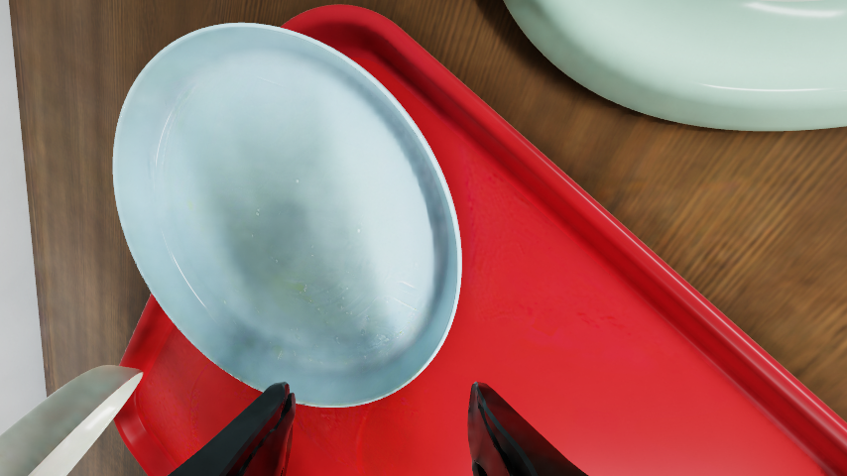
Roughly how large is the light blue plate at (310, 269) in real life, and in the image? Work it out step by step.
Physical size ≈ 18.4 cm
Opposite edges: (172, 41), (402, 386)
Apparent size = √((402 − 172)² + (386 − 41)²) = 415 px
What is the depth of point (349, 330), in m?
0.207
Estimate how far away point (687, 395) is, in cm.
14.4
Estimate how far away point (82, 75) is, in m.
0.272
